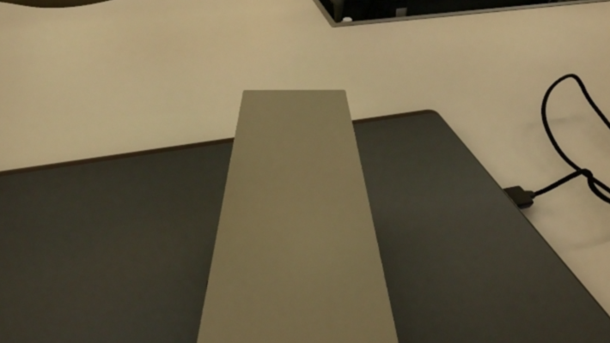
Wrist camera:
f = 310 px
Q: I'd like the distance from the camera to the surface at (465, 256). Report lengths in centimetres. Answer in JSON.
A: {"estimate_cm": 16.8}
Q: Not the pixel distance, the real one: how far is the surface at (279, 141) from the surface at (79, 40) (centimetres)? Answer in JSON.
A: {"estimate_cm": 39.9}
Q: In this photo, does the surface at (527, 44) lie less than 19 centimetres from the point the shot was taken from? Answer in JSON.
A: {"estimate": false}
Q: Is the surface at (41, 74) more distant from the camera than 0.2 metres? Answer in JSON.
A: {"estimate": true}
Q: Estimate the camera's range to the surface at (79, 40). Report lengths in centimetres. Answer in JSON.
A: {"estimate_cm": 37.1}
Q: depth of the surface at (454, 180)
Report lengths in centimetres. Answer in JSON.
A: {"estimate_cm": 20.4}
